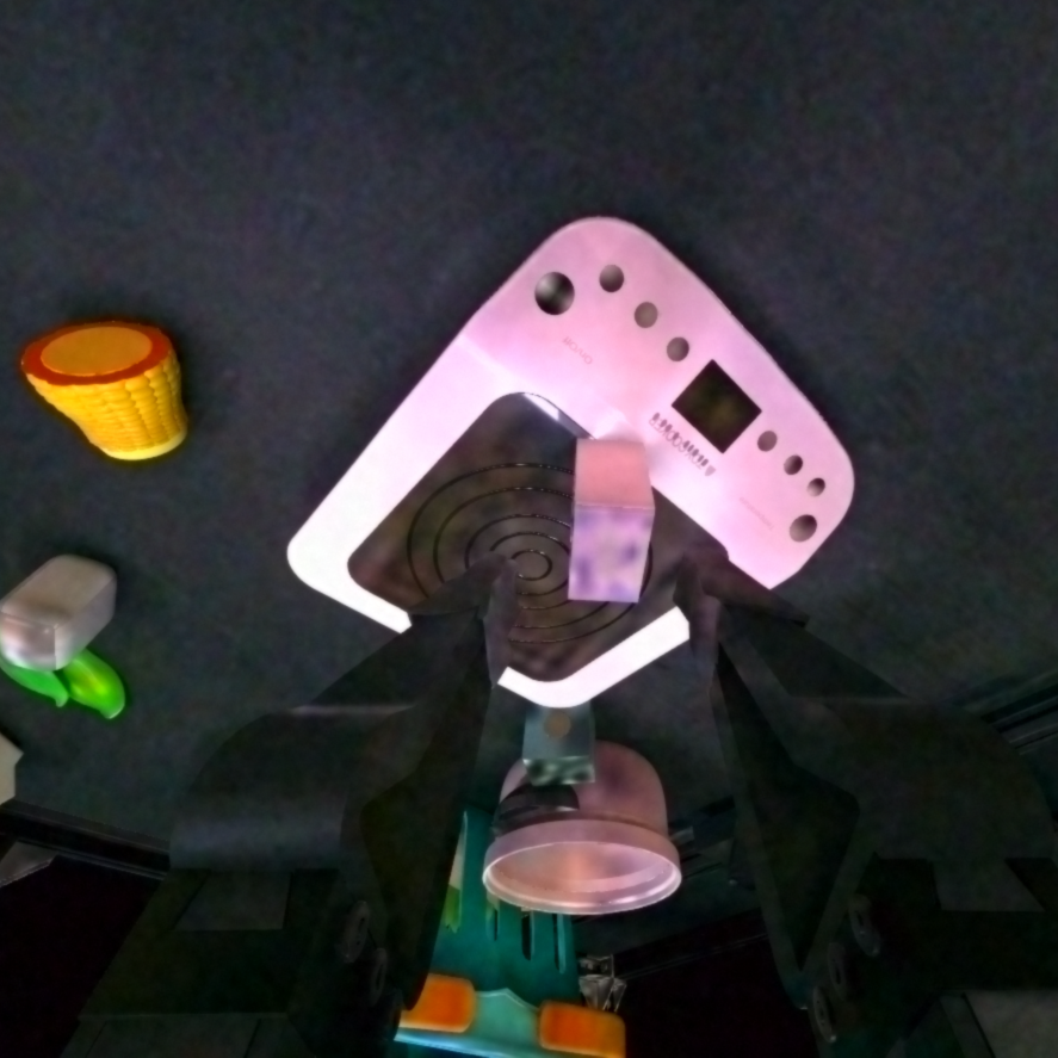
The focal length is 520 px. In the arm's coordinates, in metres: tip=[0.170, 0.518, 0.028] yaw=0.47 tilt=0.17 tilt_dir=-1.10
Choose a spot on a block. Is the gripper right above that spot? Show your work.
Block: pixel (594, 568)
Going straight down, the gripper lands at: (596, 536)
Error right in the image ~ -0.001 m
Error up in the image ~ -0.012 m
Image right, in the arm's axes = (cos(yaw), sin(yaw)) = (cos(0.47), sin(0.47)) = (0.892, 0.453)
Image up, in the arm's axes = (-sin(yaw), cos(yaw)) = (-0.453, 0.892)
Move = error right * image right + error up * image up = -0.001 * (0.892, 0.453) + (-0.012) * (-0.453, 0.892) = (0.005, -0.011) m
Goal = tip + move = (0.170, 0.518) + (0.005, -0.011) = (0.175, 0.507) m
Length of the move = sqrt(0.005**2 + (-0.011)**2) = 0.012 m
Lined up (within 0.02 m)? 0.012 < 0.02, so yes
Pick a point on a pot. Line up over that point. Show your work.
Pot: pixel (593, 854)
Going straight down, the gripper lands at: (596, 536)
Error right in the image ~ 0.001 m
Error up in the image ~ -0.328 m
Image right, in the arm's axes = (cos(yaw), sin(yaw)) = (cos(0.47), sin(0.47)) = (0.892, 0.453)
Image up, in the arm's axes = (-sin(yaw), cos(yaw)) = (-0.453, 0.892)
Move = error right * image right + error up * image up = 0.001 * (0.892, 0.453) + (-0.328) * (-0.453, 0.892) = (0.149, -0.292) m
Goal = tip + move = (0.170, 0.518) + (0.149, -0.292) = (0.319, 0.226) m
Length of the move = sqrt(0.149**2 + (-0.292)**2) = 0.328 m
Lined up before the move (within 0.02 m)? 0.328 >= 0.02, so no
